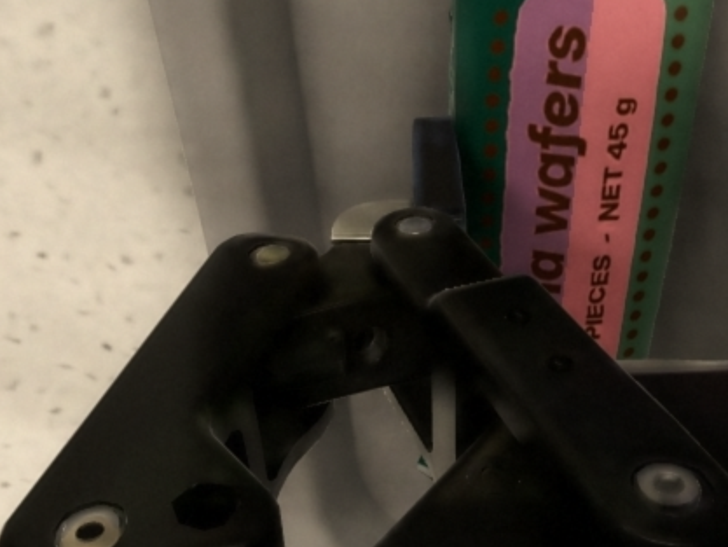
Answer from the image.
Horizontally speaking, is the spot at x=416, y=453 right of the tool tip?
no
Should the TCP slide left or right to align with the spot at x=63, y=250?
left
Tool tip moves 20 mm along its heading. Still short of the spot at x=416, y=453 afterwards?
no
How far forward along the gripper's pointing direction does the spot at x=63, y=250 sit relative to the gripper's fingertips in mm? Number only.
12
